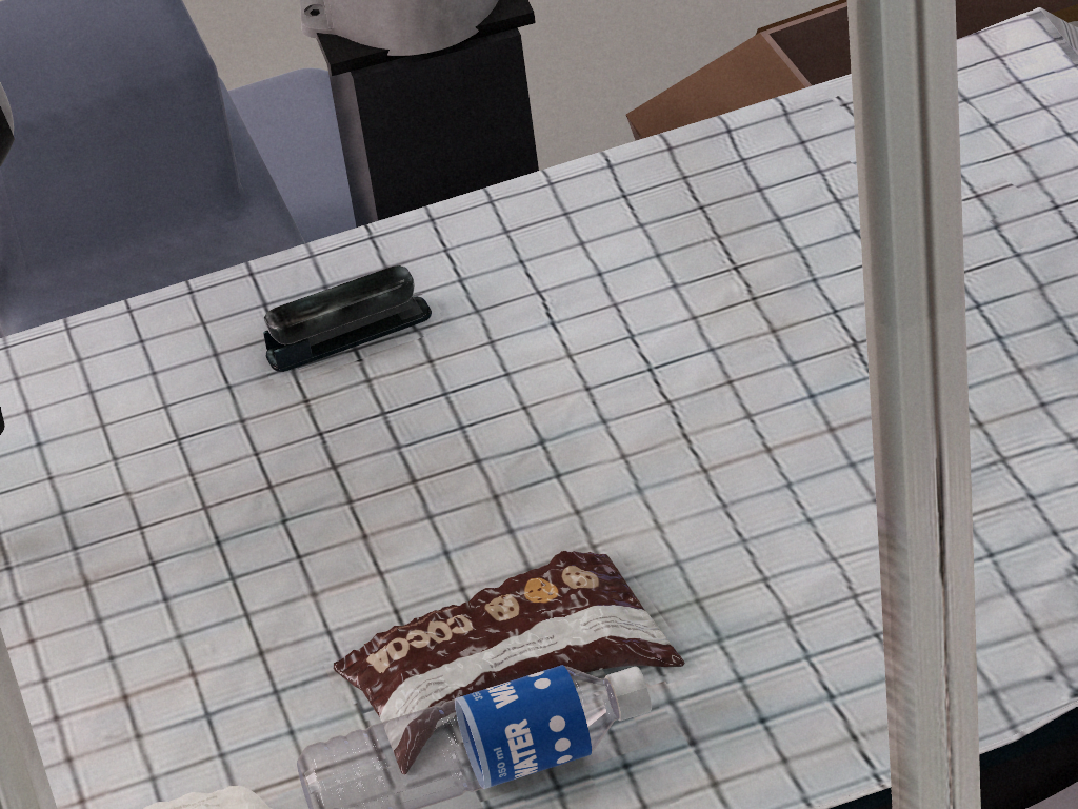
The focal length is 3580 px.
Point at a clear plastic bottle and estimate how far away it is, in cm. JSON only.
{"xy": [420, 763], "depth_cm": 224.2}
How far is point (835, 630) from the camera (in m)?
2.356
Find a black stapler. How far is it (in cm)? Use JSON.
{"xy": [374, 310], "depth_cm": 259.6}
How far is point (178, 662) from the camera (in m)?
2.397
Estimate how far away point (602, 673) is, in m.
2.350
